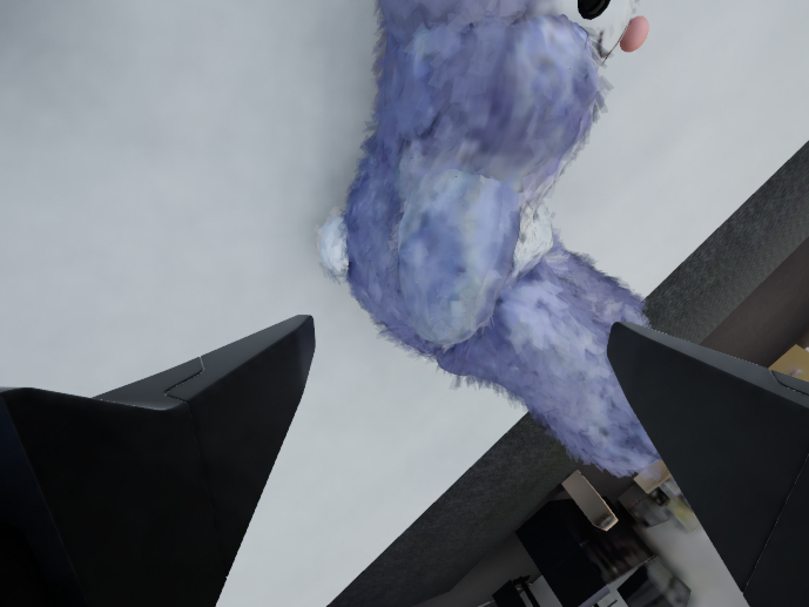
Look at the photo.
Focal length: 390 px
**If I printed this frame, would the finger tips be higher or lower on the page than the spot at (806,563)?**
higher

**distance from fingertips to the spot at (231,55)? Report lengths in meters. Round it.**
0.16 meters

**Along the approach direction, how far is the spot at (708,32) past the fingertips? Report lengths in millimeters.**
240 millimeters

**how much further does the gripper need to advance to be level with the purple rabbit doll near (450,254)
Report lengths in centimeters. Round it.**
3 centimeters

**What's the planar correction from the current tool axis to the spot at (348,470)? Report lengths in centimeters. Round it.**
8 centimeters left, then 27 centimeters down

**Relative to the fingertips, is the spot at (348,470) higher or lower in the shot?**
lower

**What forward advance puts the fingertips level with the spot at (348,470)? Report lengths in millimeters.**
215 millimeters

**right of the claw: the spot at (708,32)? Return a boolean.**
true

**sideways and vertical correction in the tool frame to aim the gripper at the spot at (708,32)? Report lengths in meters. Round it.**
0.20 meters right, then 0.12 meters up

